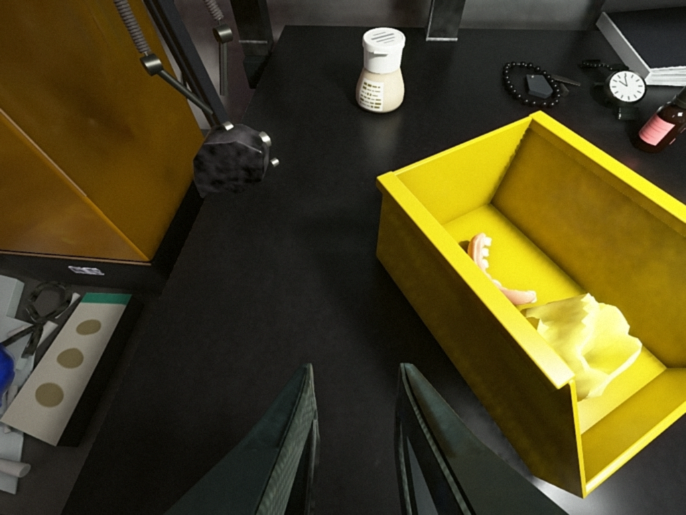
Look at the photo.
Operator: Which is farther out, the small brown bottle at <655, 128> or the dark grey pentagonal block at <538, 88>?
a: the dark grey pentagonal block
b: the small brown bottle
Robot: a
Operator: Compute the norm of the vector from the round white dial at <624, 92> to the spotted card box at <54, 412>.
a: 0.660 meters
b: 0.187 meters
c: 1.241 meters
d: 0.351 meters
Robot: a
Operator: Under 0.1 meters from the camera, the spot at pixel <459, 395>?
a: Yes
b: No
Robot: b
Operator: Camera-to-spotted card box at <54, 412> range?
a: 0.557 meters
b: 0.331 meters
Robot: b
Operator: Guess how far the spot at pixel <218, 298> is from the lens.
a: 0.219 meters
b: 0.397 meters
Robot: a
